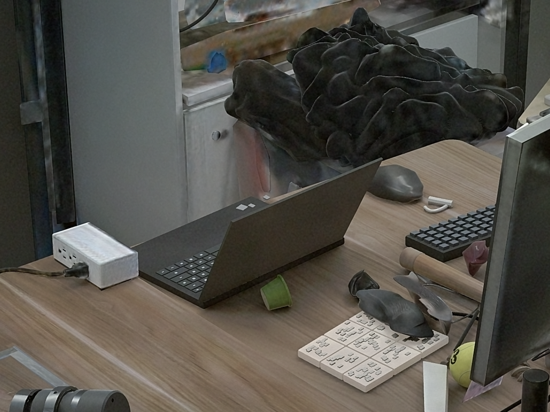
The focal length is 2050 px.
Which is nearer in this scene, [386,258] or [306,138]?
[386,258]

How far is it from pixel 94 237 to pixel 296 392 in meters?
0.515

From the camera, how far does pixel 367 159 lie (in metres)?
3.985

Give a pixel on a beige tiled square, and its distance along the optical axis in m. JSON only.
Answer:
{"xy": [385, 354], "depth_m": 3.038}

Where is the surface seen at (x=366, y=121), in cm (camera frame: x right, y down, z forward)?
(17.7, -16.4, 396.9)

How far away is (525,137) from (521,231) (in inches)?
5.43

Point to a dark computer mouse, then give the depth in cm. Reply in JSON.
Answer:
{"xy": [400, 182], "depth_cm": 350.8}

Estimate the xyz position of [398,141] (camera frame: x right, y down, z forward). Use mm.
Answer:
(237, -125, 3954)

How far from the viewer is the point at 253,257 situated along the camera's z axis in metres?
3.184

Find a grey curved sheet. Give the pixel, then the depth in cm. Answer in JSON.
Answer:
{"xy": [435, 309], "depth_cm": 308.2}

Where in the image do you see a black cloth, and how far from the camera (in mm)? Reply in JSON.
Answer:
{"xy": [419, 107], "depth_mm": 3943}

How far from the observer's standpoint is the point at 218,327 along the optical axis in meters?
3.057

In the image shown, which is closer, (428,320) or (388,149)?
(428,320)

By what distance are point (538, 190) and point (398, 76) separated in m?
1.474

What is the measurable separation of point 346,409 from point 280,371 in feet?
0.462

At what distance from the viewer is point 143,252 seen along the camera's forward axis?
10.985 ft

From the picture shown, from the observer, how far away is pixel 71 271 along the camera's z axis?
3164 mm

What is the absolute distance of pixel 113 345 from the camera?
301.8 cm

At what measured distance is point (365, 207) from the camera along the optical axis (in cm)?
350.2

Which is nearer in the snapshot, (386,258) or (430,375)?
(430,375)

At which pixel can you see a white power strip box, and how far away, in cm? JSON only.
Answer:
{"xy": [109, 256], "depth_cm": 316.8}

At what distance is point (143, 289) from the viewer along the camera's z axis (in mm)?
3169

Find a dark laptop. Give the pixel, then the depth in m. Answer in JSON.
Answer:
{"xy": [288, 225], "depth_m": 3.176}
